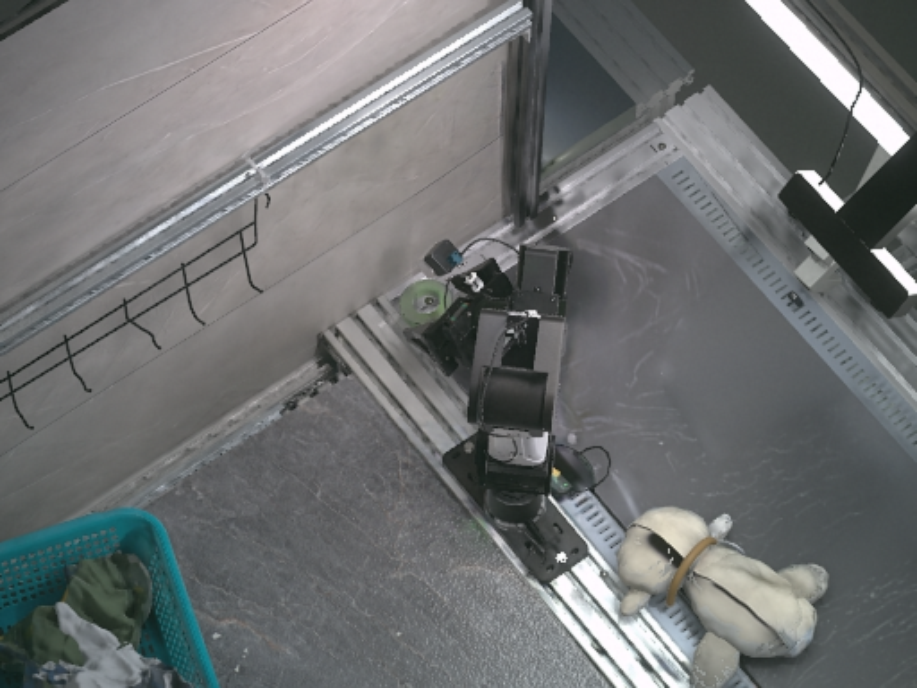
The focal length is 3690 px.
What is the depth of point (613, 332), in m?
4.378
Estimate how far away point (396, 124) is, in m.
4.108
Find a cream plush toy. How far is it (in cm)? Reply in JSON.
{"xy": [719, 593], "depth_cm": 414.4}
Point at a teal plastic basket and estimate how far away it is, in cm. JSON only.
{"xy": [128, 533], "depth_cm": 416.8}
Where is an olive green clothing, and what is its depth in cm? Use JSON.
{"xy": [106, 604], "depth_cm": 414.4}
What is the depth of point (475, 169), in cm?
432.9
